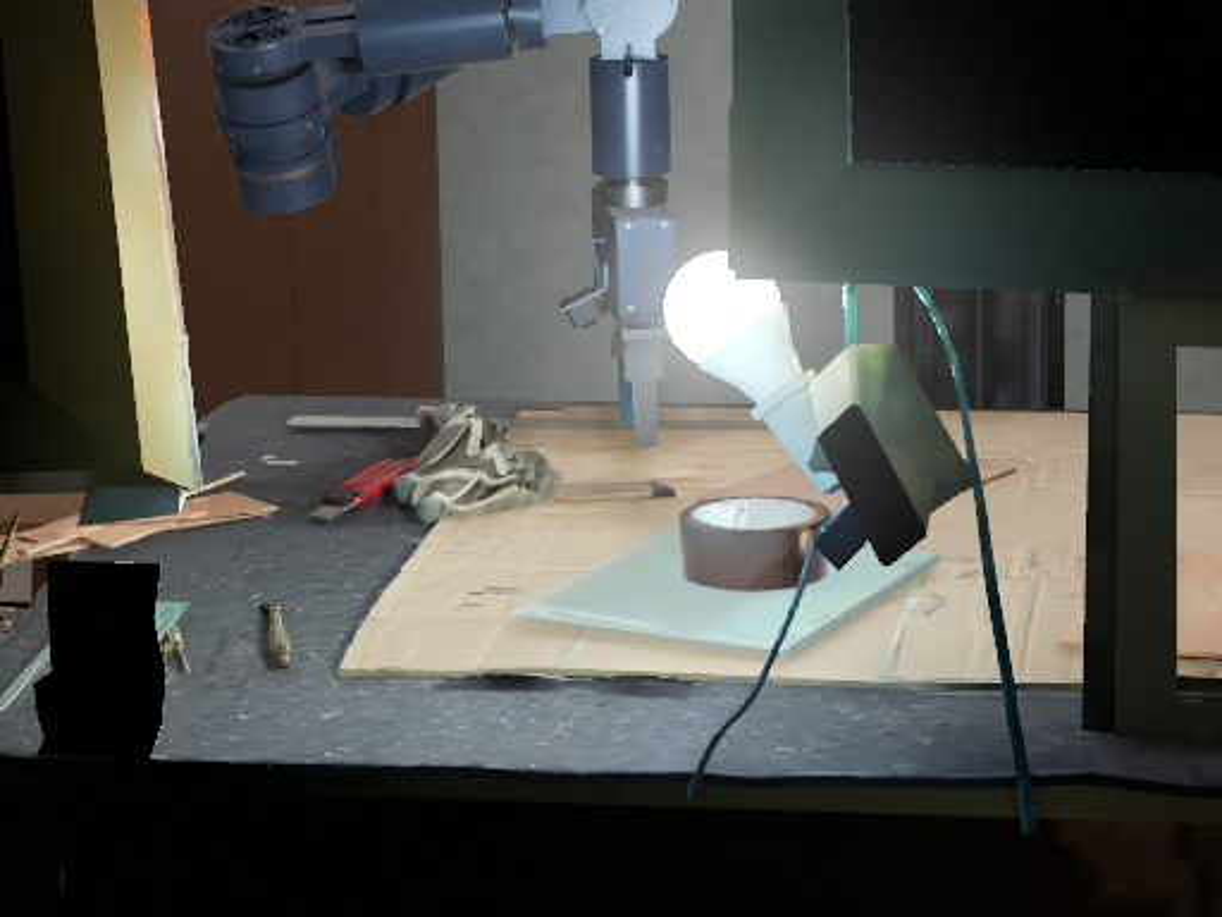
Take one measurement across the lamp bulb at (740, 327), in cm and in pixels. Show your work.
Actual size ≈ 9.2 cm
Edges: (670, 282), (801, 367)
Size in pixels = √((801 - 670)² + (367 - 282)²) = 156 px
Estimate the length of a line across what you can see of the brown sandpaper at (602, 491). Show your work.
Actual size ≈ 8.7 cm
Edges: (554, 494), (672, 489)
Size in pixels = √((672 - 554)² + (494 - 489)²) = 118 px
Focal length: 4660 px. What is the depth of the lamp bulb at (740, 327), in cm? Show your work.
Distance from the camera = focal length × actual size / size in pixels = 4660 × 9.2 / 156 = 274.8 cm
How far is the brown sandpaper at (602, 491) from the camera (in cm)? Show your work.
Distance from the camera = focal length × actual size / size in pixels = 4660 × 8.7 / 118 = 343.6 cm
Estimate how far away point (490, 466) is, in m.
3.385
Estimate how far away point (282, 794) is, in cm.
286.6
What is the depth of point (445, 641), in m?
3.047
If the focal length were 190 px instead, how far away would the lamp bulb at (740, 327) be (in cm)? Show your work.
Distance from the camera = focal length × actual size / size in pixels = 190 × 9.2 / 156 = 11.2 cm
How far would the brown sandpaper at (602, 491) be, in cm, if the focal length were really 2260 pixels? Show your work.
Distance from the camera = focal length × actual size / size in pixels = 2260 × 8.7 / 118 = 166.6 cm
